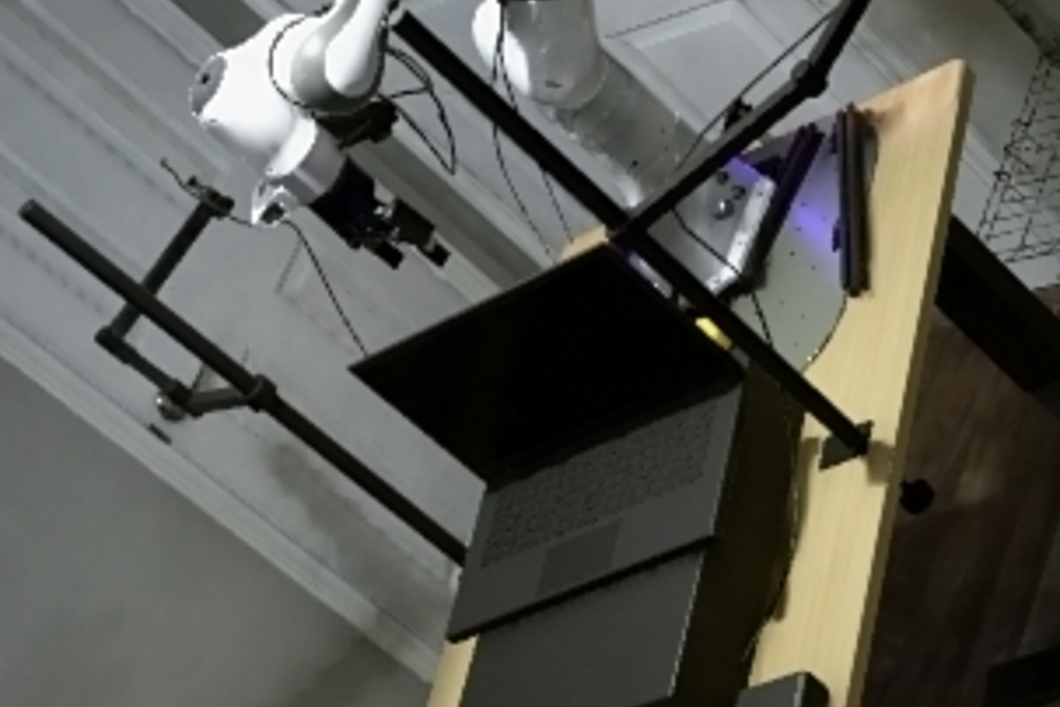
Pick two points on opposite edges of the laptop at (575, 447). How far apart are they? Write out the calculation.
Physical span ≈ 34.4 cm
Edge pixels: (513, 284), (626, 578)
Span in the image = √((626 - 513)² + (578 - 284)²) = 315 px
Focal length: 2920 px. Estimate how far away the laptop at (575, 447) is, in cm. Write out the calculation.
Depth = focal length × physical span / span in the image = 2920 × 34.4 / 315 = 318.9 cm
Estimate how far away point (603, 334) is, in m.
3.221
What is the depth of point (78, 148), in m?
4.894
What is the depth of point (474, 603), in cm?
333.5
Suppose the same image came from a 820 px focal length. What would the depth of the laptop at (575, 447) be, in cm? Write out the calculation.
Depth = focal length × physical span / span in the image = 820 × 34.4 / 315 = 89.5 cm
